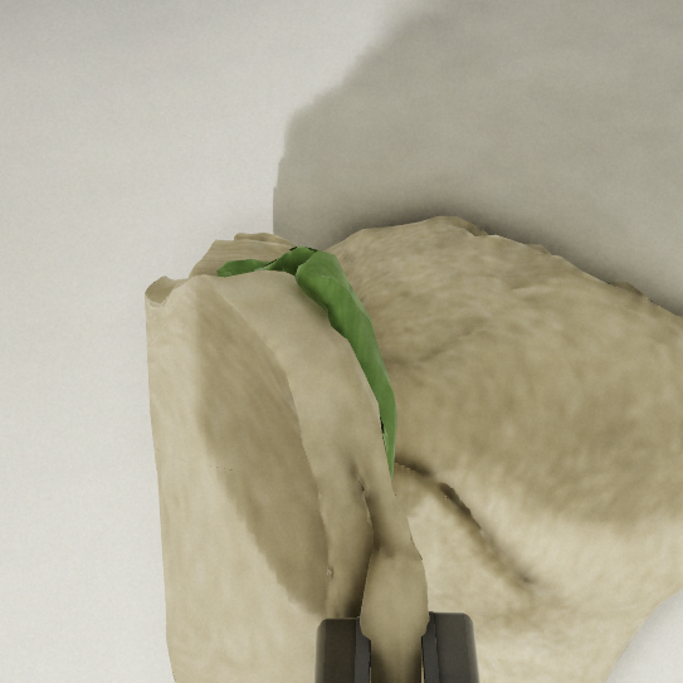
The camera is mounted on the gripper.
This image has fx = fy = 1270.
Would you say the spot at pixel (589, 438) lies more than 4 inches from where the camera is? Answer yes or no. Yes.
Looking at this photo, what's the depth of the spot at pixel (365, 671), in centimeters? About 15.3 centimeters.
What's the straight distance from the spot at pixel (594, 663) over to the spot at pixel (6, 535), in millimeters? About 132 millimeters.
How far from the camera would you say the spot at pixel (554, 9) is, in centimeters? About 27.0 centimeters.
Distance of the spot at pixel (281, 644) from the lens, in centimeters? About 18.7 centimeters.
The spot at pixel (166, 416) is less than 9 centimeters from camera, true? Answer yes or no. No.
